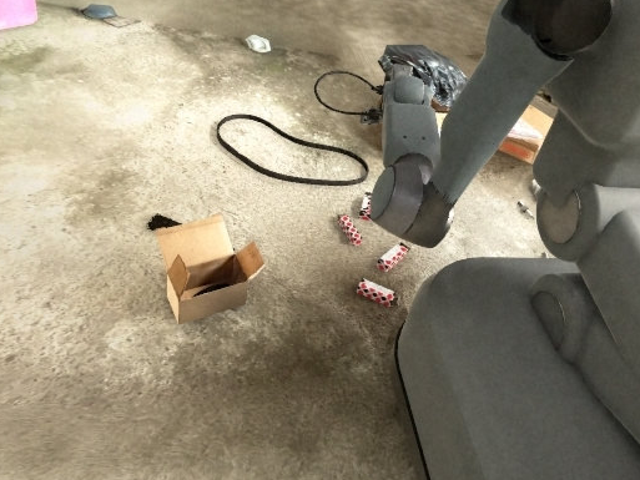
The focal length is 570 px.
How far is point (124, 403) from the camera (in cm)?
99.8
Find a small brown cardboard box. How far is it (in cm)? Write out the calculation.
Pixel: (187, 244)
Edge pixels: (167, 277), (257, 249)
Apparent size = sqrt((257 - 167)^2 + (277 - 249)^2) = 94 px
Physical size ≈ 19.2 cm
Distance = focal length * physical size / apparent size = 570 * 19.2 / 94 = 116.4 cm
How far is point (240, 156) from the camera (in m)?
1.608
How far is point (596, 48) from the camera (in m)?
0.740
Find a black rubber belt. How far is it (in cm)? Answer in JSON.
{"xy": [253, 166], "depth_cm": 158.4}
